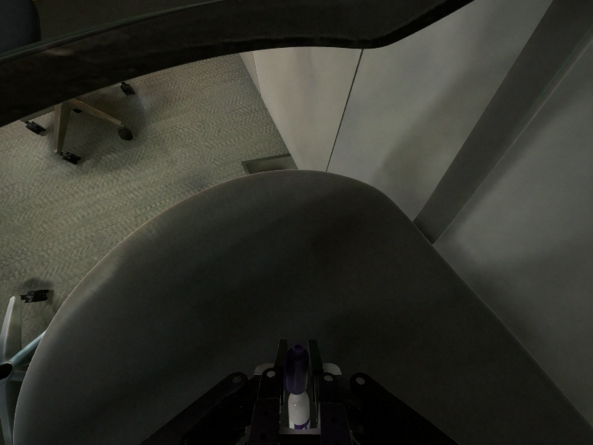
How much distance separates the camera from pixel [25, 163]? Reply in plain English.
The photo places pixel [25, 163] at a depth of 110.2 centimeters.

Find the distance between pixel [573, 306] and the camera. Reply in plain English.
From the lens, pixel [573, 306] is about 19.6 centimeters away.

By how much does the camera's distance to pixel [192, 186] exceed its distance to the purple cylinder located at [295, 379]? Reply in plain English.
The extra depth of pixel [192, 186] over the purple cylinder located at [295, 379] is 93.3 centimeters.

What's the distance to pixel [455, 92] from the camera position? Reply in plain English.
The photo places pixel [455, 92] at a depth of 21.8 centimeters.

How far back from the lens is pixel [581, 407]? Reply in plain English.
Pixel [581, 407] appears at a camera distance of 22.7 centimeters.

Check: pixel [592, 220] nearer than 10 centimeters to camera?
no

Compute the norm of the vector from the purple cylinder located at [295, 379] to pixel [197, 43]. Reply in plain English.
Measured in 3D, the distance from the purple cylinder located at [295, 379] to pixel [197, 43] is 24.6 centimeters.

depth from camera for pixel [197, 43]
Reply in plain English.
The z-distance from the camera to pixel [197, 43] is 12.0 centimeters.

